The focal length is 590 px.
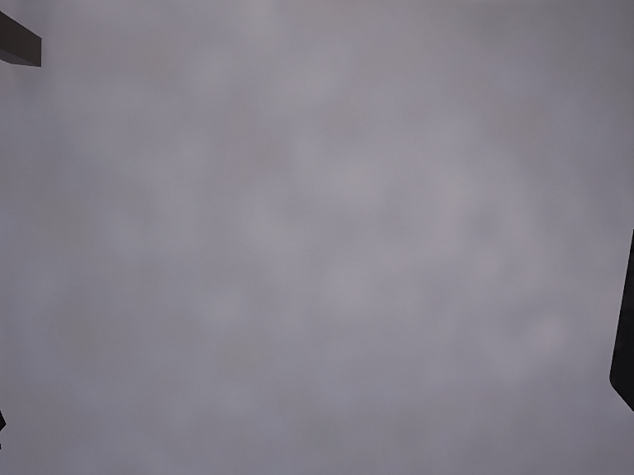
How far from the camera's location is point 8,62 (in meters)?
0.811

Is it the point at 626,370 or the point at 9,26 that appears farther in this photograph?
the point at 9,26

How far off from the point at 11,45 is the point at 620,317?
77.7 cm

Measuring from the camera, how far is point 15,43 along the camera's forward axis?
0.709m

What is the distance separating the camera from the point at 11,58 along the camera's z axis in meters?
0.760

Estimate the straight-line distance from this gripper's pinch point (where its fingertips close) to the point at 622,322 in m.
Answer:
0.036

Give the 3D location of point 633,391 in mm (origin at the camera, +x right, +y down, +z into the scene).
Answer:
(35, 17, 65)

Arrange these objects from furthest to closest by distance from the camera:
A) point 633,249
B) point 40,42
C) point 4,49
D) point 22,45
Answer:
point 40,42 → point 22,45 → point 4,49 → point 633,249

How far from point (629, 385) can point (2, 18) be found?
75.0 centimetres

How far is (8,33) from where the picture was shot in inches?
26.80

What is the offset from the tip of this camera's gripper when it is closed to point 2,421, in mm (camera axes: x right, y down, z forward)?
(-34, 13, 3)

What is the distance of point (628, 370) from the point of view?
0.066 m

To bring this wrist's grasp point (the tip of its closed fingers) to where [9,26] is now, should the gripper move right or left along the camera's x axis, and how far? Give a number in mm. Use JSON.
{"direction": "left", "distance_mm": 356}

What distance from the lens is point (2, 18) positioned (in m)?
0.657

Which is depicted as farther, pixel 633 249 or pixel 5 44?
pixel 5 44

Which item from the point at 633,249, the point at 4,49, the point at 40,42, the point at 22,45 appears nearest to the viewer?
the point at 633,249

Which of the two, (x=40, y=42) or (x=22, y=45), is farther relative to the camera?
(x=40, y=42)

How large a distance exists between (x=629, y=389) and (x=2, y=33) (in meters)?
0.751

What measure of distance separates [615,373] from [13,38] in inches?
31.06

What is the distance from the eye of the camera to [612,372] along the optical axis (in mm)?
69

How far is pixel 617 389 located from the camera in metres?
0.068

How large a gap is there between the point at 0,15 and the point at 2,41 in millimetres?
28

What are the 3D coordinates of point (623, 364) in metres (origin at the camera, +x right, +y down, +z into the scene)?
(0.035, 0.014, 0.067)

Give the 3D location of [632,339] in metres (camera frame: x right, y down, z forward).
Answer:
(0.035, 0.011, 0.064)

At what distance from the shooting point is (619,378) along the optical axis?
0.068 metres
